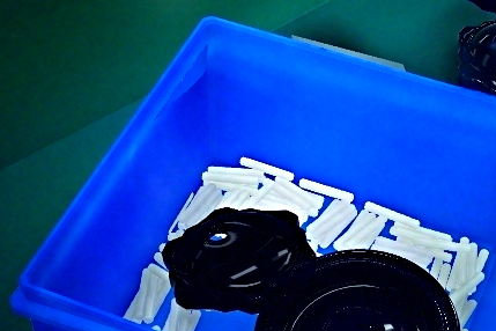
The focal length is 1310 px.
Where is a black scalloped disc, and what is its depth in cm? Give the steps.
Location: (214, 278)
Endpoints: (163, 257), (317, 264)
Apparent size = √((317 − 163)² + (264 − 257)²) = 154 px
Real size ≈ 4.9 cm
Depth = focal length × real size ÷ apparent size = 1310 × 4.9 ÷ 154 = 41.7 cm
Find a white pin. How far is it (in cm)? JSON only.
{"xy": [260, 197], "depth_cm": 43.3}
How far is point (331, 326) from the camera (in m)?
0.39
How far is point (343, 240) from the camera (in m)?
0.43
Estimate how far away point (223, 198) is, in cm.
43.8
